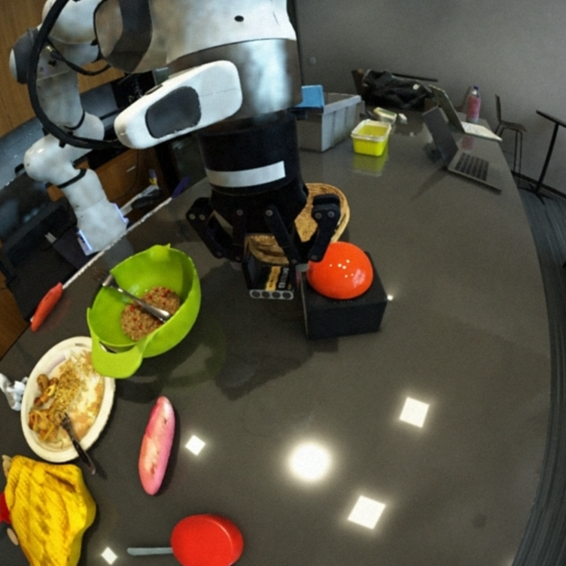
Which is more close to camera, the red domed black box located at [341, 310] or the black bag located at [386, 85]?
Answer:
The red domed black box.
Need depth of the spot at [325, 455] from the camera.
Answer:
27.1 cm.
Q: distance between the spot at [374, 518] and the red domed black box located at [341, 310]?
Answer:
25.4 cm.
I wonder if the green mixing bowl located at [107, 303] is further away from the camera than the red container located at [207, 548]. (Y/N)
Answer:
Y.
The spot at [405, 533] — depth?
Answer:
19.1 cm.
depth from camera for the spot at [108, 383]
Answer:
33.2 cm.
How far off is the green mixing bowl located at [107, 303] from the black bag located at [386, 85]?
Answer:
177.4 cm.
